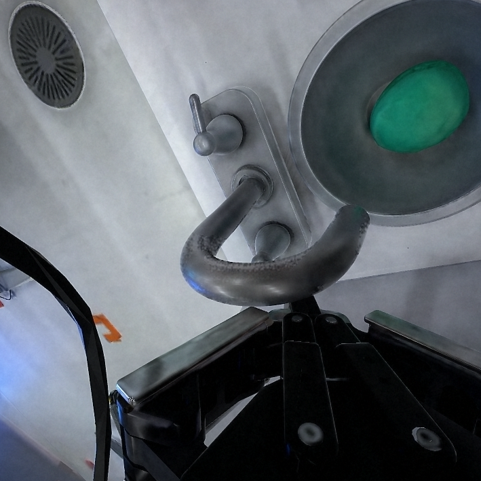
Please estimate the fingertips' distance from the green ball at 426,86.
~17.3 cm.
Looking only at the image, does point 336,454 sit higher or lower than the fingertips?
Lower.
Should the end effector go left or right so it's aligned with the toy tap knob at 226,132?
Left.
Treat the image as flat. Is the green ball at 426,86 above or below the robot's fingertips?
Above.
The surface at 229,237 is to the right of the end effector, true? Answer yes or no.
No.
